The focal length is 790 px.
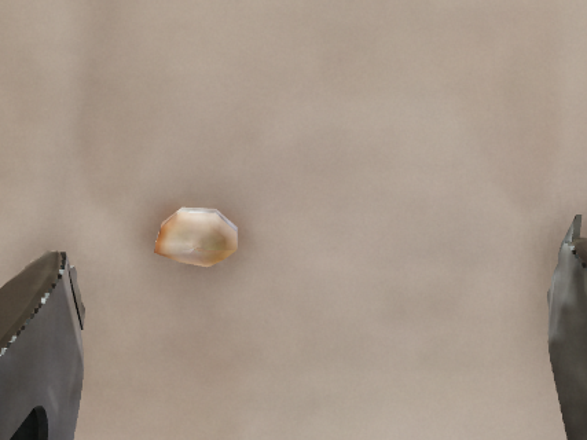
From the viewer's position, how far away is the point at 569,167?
10.3cm

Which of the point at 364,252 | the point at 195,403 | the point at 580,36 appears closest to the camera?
the point at 580,36

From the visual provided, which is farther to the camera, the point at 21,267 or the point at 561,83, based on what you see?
the point at 21,267

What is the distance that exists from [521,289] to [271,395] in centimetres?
4.7

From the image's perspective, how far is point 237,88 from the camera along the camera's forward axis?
0.314 ft

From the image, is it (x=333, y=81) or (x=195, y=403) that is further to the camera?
(x=195, y=403)

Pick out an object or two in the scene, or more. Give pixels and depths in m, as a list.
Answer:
- shell crumb [183, 235]: 0.107 m

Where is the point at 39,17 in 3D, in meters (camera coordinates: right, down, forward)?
(-0.029, -0.023, 0.090)

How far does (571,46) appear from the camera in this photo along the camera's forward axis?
92 millimetres

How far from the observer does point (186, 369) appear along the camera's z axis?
0.432 feet

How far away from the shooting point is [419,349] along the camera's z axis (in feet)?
0.419

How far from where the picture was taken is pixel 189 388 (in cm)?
13.5

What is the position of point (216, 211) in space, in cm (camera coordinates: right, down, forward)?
(-1.1, -0.1, 10.7)

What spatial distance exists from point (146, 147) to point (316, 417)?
0.063m

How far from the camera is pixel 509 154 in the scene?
102 mm

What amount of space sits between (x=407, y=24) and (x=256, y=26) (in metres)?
0.017

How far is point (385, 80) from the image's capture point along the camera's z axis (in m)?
0.095
